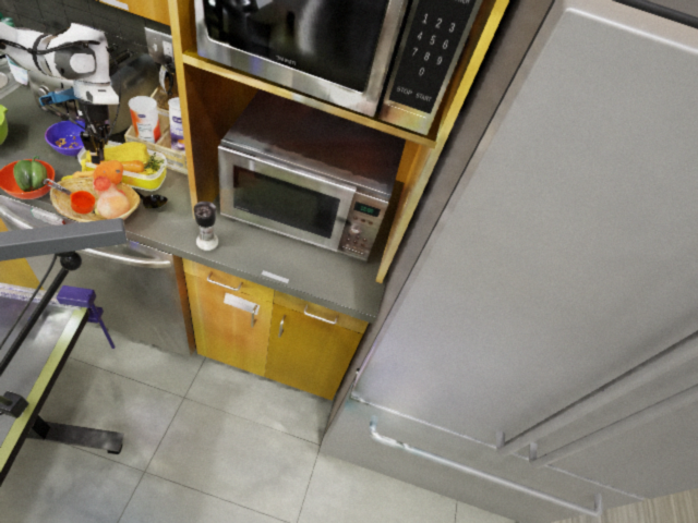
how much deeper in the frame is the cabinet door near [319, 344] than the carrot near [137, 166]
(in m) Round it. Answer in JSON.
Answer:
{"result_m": 0.2}
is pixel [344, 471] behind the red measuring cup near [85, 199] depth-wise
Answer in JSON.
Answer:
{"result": true}
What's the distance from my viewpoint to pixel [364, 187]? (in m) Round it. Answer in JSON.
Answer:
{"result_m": 1.2}
